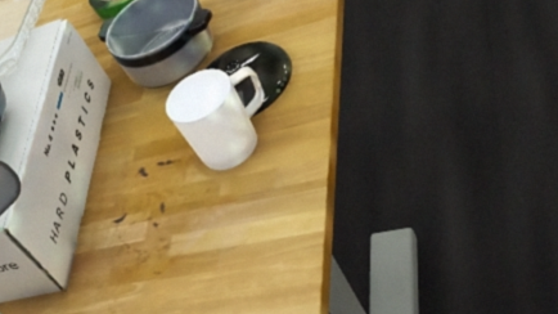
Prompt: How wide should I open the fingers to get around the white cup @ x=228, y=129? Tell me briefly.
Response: The white cup @ x=228, y=129 measures 10 cm across.

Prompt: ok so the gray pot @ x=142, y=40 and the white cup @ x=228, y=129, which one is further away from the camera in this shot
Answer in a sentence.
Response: Out of the gray pot @ x=142, y=40 and the white cup @ x=228, y=129, the one further from the camera is the gray pot.

